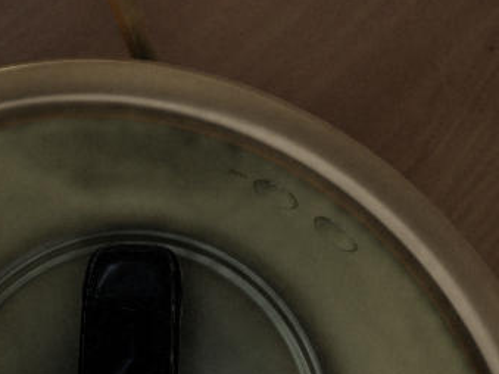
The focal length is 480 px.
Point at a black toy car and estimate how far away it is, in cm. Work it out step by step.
Location: (139, 307)
Edge pixels: (78, 370), (179, 373)
Apparent size = sqrt((179 - 78)^2 + (373 - 370)^2) = 101 px
Physical size ≈ 2.7 cm
Distance = focal length * physical size / apparent size = 480 * 2.7 / 101 = 12.8 cm
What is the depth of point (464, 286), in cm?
8.5
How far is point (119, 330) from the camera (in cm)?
12.2
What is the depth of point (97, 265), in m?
0.128
